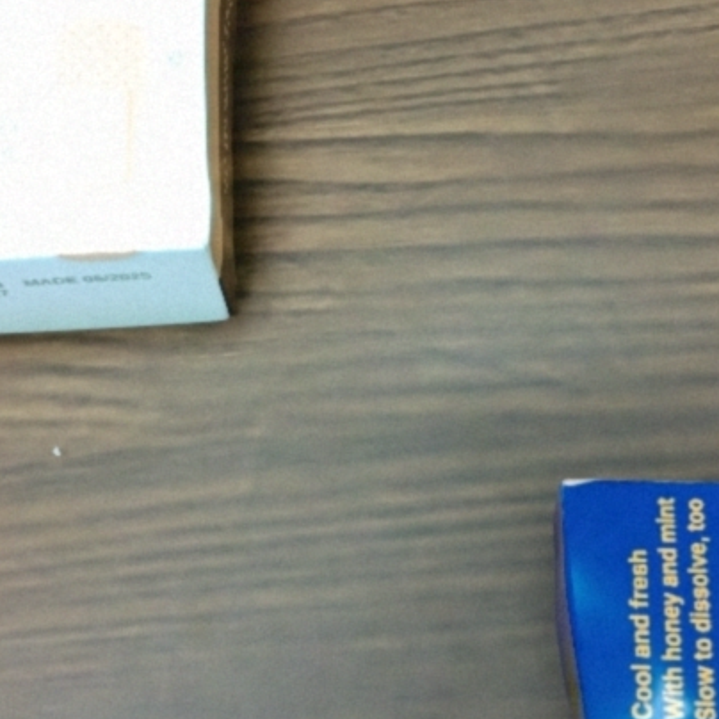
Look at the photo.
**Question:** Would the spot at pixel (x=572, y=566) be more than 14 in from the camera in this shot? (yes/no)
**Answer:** No

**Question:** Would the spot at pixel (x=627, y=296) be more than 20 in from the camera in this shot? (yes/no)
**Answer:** No

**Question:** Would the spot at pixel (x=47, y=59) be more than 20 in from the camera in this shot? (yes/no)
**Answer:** No

